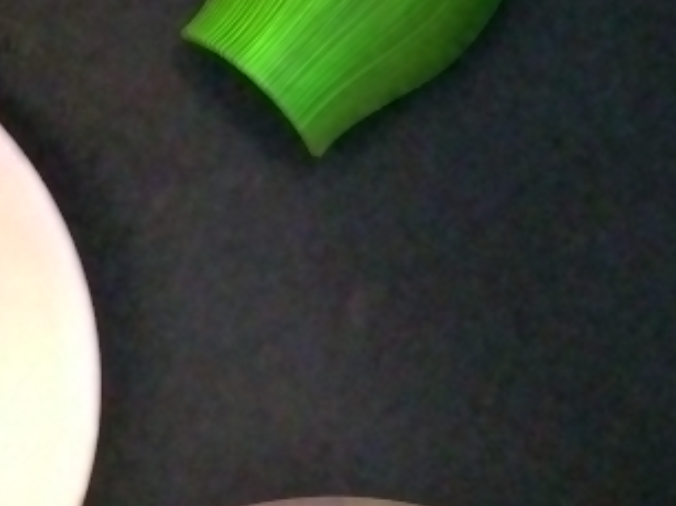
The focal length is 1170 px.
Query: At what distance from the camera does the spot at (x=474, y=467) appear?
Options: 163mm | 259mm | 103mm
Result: 163mm
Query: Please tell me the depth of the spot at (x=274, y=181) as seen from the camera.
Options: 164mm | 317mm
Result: 164mm
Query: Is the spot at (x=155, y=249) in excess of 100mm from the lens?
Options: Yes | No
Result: Yes
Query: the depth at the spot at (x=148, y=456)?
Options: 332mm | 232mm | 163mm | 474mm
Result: 163mm
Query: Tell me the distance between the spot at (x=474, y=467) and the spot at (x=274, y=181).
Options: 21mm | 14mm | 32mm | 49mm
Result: 49mm
